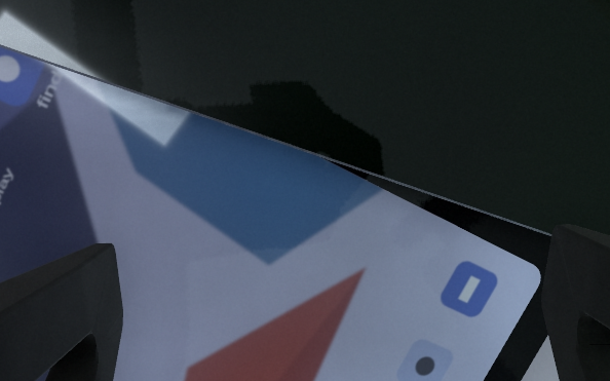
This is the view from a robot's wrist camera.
> Along the viewing direction, how far away is the spot at [364, 241] (m)? Tell me briefly.
Approximately 0.158 m.
> The spot at [561, 216]: less than 0.3 m from camera? (yes/no)
yes
> From the camera, how far is the spot at [179, 273] (m)? Tell me briefly.
Depth: 0.151 m.
> Which lies at a shorter distance from the camera: the spot at [262, 172] or the spot at [3, 311]? Tell me briefly.
Looks like the spot at [3, 311].
> Which of the spot at [586, 265] or the spot at [431, 354] is the shorter distance from the camera? Tell me briefly.
Pretty sure it's the spot at [586, 265].
